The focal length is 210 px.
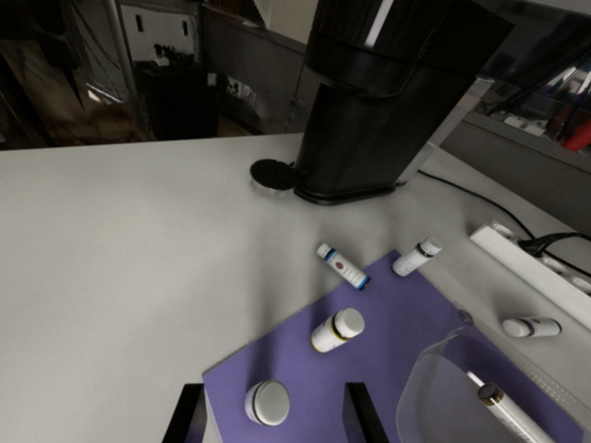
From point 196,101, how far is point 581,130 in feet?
6.754

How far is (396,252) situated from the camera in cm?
37.2

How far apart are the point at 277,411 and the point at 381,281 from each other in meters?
0.236

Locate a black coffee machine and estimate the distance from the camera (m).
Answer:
[362, 45], 0.214 m

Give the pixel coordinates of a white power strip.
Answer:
(587, 300)

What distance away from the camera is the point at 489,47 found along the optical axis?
301 millimetres

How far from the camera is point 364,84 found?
239 mm

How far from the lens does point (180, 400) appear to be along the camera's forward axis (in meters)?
0.078

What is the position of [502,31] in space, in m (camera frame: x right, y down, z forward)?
(0.268, -0.253, 0.289)

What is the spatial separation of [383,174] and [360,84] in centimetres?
22.6

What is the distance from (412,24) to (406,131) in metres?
0.172

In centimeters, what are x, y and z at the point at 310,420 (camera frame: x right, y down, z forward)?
(1.0, 17.8, 19.8)

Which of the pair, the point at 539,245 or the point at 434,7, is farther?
the point at 539,245

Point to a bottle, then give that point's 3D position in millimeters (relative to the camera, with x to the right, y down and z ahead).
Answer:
(357, 276), at (78, 71, 288)

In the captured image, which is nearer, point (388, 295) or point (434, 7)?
point (434, 7)

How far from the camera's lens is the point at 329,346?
8.41 inches

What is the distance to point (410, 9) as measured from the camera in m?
0.195

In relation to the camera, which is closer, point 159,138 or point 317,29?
point 317,29

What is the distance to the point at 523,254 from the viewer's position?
0.413m

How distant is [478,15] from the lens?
0.822 feet
